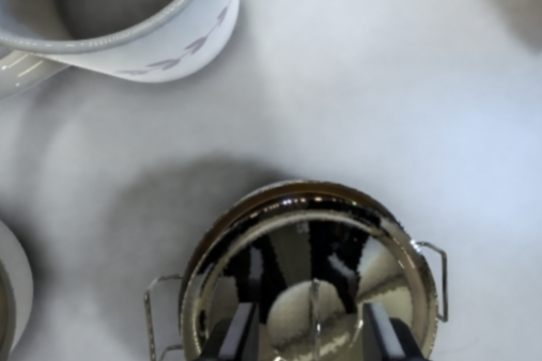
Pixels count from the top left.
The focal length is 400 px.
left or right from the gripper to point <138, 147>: left
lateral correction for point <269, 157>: left
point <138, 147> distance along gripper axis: 0.04m
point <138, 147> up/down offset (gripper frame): 0.06m up
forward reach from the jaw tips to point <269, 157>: 0.05m
